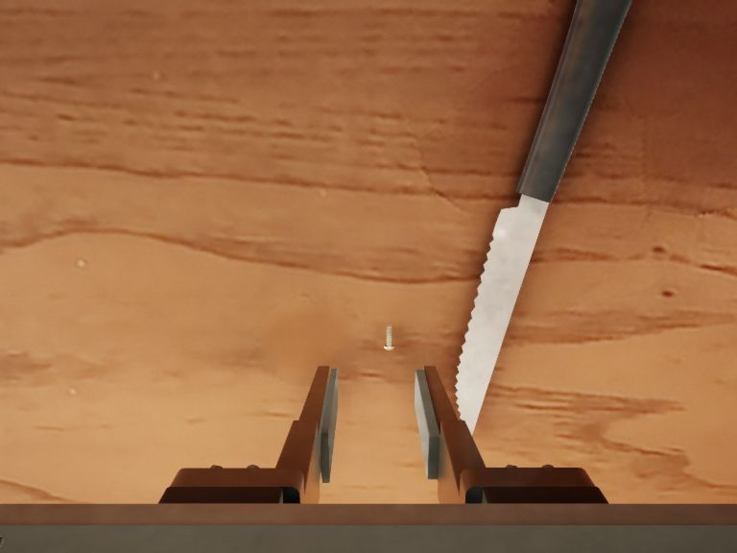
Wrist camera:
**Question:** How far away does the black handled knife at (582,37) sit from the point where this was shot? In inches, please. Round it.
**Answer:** The camera is 6 inches from the black handled knife at (582,37).

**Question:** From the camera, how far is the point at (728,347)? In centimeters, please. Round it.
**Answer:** 20 centimeters, roughly.

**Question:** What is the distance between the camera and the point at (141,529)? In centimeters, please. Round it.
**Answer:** It's roughly 9 centimeters from the lens.

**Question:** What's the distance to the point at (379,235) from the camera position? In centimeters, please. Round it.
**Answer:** I'd say 19 centimeters.

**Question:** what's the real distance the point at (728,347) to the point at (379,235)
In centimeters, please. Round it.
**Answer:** 14 centimeters

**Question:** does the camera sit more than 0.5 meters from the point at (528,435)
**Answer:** no

